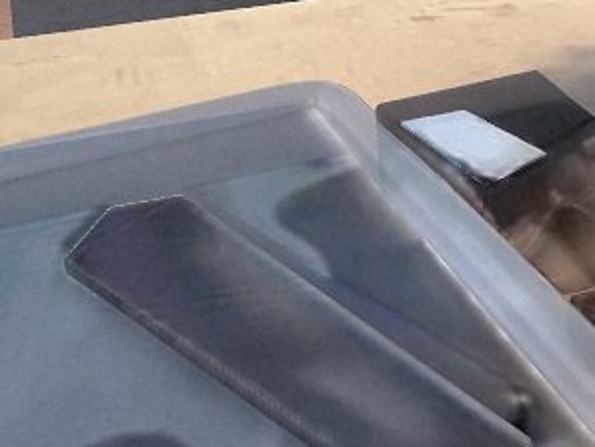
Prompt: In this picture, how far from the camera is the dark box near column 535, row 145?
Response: ~235 millimetres

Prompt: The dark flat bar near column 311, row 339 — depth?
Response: ~183 millimetres

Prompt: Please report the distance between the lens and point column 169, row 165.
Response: ~258 millimetres

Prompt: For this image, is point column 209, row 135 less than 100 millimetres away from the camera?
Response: no

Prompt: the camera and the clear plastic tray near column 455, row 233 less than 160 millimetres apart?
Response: no

